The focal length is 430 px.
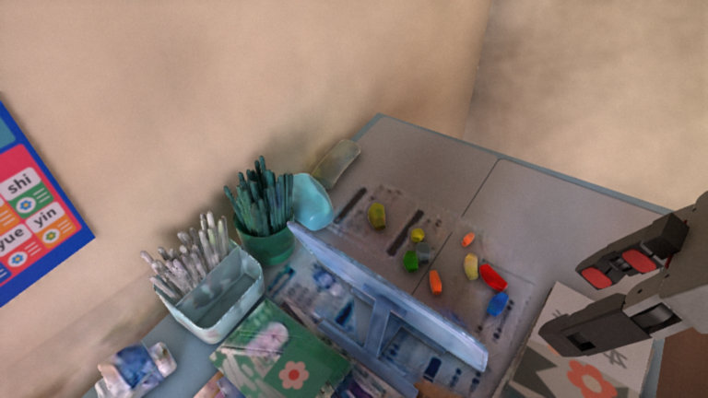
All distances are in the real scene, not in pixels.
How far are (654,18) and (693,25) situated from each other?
0.367 ft

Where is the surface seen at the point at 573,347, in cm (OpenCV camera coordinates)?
(25.8, 17.5, 50.5)

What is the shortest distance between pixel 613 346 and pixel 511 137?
1.644 m

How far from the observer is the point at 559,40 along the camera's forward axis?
5.293 feet

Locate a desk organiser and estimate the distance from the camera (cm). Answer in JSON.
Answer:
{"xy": [199, 312], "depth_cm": 70.8}

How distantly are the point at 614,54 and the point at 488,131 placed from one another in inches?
23.86

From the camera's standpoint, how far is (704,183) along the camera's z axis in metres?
1.643

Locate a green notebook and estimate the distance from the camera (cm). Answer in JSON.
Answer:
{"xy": [294, 351], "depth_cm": 65.4}

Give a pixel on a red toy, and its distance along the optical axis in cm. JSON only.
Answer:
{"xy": [491, 275], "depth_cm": 75.7}

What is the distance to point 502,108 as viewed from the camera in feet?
6.280

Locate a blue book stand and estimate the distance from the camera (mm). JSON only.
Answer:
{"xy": [419, 315], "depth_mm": 548}

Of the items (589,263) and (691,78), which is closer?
(589,263)

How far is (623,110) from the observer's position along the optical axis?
164.0 cm

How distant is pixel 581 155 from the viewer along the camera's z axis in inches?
72.74

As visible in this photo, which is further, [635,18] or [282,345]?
[635,18]

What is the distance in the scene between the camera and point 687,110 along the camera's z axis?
1.524 m

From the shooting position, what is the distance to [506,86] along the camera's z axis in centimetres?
184.0

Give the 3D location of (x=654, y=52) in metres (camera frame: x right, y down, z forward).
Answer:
(1.028, -0.500, 1.473)

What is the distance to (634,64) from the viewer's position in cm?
152.5

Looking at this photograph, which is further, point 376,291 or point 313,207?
point 313,207

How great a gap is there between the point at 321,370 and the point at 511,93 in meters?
1.583
